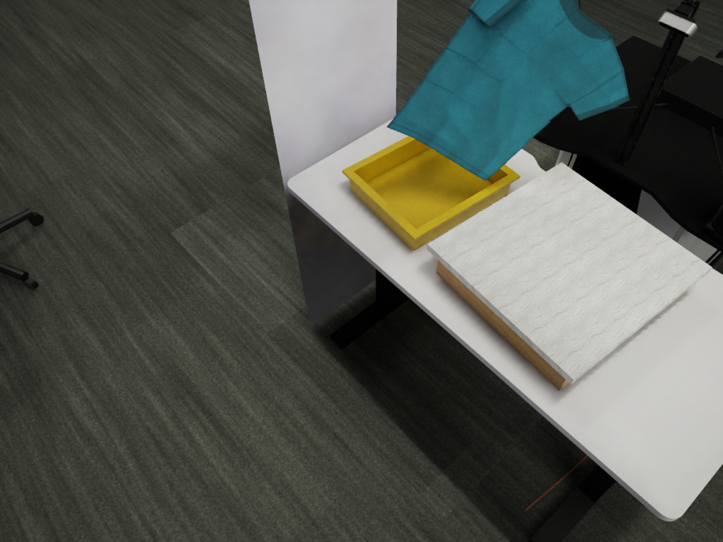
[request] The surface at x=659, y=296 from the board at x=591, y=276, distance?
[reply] approx. 0.14m
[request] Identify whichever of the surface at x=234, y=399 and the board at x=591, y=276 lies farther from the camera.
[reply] the surface at x=234, y=399
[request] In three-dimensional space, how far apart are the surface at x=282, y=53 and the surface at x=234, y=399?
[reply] approx. 1.20m
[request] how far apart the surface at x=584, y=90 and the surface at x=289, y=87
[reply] approx. 0.68m
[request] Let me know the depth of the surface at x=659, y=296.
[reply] approx. 1.23m
